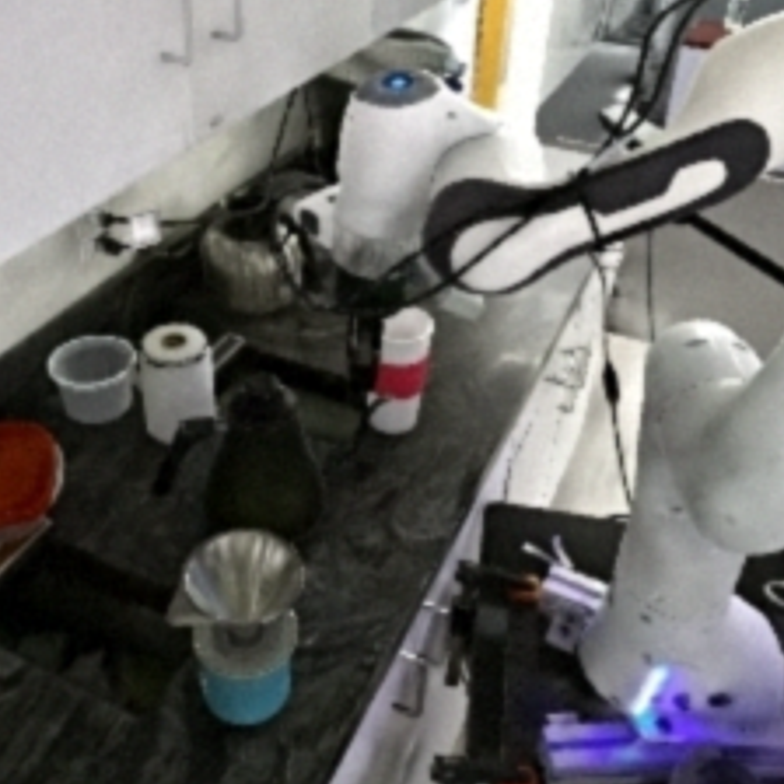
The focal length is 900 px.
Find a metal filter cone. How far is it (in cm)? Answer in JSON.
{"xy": [260, 593], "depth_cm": 84.7}
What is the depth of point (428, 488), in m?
1.14
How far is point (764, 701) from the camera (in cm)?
90.4
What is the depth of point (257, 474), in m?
1.01
